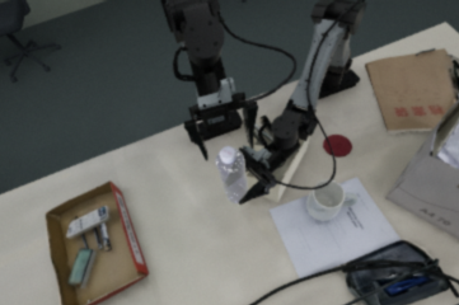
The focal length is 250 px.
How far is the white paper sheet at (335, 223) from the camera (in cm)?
73.0
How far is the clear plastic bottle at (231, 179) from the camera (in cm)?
51.0
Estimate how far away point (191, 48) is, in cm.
35.1
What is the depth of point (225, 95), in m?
0.37
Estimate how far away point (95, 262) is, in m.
0.76
